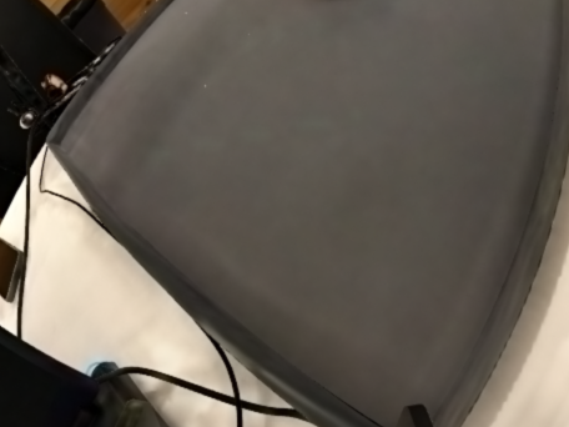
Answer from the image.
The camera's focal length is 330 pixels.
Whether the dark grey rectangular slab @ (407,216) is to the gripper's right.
Yes.

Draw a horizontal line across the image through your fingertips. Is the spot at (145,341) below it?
No.

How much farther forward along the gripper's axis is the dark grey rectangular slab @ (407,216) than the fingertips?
107 mm.

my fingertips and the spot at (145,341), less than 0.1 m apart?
No.

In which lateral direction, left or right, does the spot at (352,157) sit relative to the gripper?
Right.

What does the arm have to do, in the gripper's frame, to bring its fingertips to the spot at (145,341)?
Left: 111 mm, then down: 85 mm, then forward: 118 mm.

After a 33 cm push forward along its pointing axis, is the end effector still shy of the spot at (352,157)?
No.

